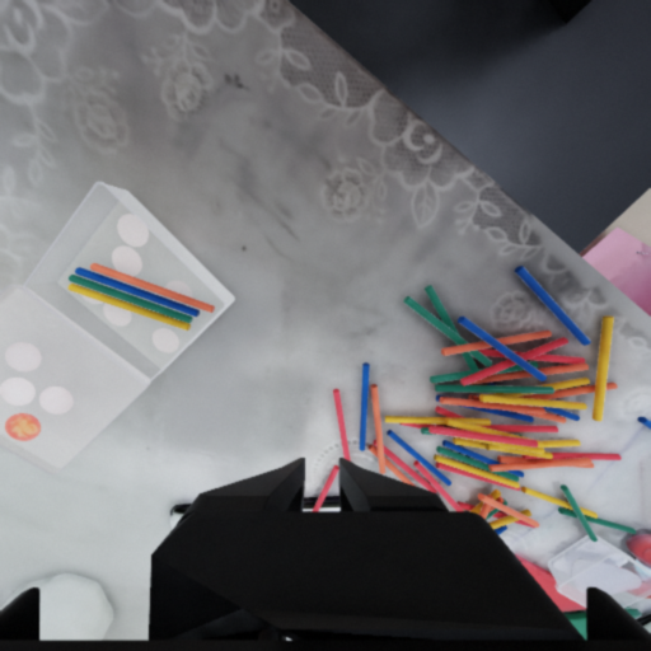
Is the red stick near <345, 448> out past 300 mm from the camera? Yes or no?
No.

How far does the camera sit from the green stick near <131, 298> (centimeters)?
Around 15.4 cm.

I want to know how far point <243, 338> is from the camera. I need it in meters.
It's 0.169 m away.

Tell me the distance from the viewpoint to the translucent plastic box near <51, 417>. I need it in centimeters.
Its depth is about 16.5 cm.

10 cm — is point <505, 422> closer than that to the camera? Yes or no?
No.

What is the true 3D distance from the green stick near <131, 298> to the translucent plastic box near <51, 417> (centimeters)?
~10.1 cm

